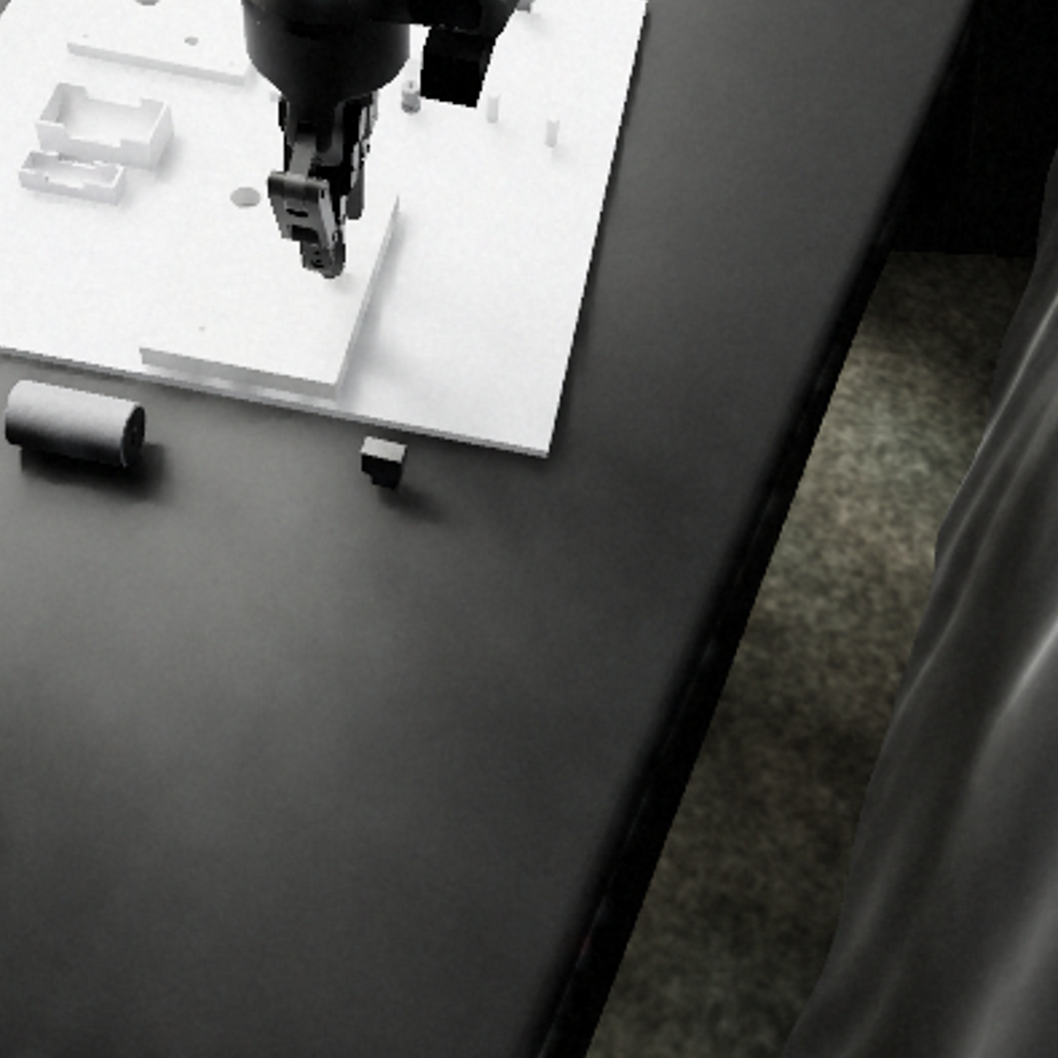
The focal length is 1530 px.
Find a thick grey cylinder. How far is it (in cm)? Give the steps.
Position in the image: (36, 416)
Opposite edges: (6, 409), (144, 437)
Apparent span = √((144 − 6)² + (437 − 409)²) = 141 px
Actual span ≈ 6.6 cm
Distance = focal length × actual span ÷ apparent span = 1530 × 6.6 ÷ 141 = 71.6 cm
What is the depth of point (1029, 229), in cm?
203.0
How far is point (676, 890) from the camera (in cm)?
146.3
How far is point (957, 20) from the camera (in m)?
1.054
